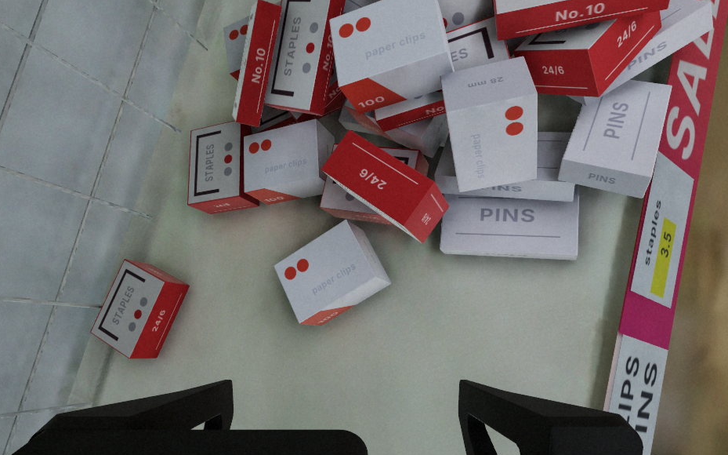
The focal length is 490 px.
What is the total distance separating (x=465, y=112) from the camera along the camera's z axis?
0.679 ft

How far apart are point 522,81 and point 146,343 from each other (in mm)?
268

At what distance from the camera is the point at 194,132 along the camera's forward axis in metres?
0.325

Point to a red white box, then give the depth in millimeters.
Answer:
[398,180], 225 millimeters

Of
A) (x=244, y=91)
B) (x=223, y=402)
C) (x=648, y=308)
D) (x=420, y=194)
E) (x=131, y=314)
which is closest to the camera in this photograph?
(x=223, y=402)

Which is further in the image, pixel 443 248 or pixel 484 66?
pixel 443 248

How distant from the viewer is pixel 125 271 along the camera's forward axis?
0.318 metres

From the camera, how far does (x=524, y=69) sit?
211mm

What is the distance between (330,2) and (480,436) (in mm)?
226

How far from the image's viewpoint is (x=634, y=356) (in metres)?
0.234

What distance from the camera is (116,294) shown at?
0.316 m

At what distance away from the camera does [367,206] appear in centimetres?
27.0

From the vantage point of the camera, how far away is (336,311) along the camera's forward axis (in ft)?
0.906

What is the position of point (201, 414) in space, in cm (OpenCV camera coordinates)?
(-4.9, 5.6, 14.5)

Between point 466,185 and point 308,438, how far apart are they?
16.7 centimetres

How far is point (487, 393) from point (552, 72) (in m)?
0.155

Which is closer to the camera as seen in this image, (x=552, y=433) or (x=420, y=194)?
(x=552, y=433)

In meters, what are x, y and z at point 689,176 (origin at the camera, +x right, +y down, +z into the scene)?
(0.170, -0.027, 0.257)
